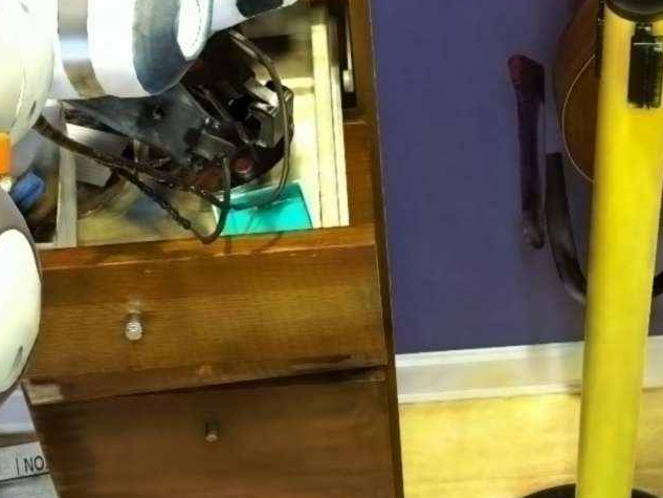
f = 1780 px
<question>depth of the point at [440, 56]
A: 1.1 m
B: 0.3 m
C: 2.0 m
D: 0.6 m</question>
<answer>C</answer>
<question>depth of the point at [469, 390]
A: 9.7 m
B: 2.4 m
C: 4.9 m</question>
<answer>B</answer>
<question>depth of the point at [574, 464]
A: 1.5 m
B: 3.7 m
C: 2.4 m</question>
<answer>C</answer>
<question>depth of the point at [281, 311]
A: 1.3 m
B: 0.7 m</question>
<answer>A</answer>
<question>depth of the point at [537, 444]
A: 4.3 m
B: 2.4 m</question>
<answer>B</answer>
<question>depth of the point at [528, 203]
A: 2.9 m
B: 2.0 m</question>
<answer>B</answer>
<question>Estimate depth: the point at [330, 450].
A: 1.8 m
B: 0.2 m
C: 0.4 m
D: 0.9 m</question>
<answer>A</answer>
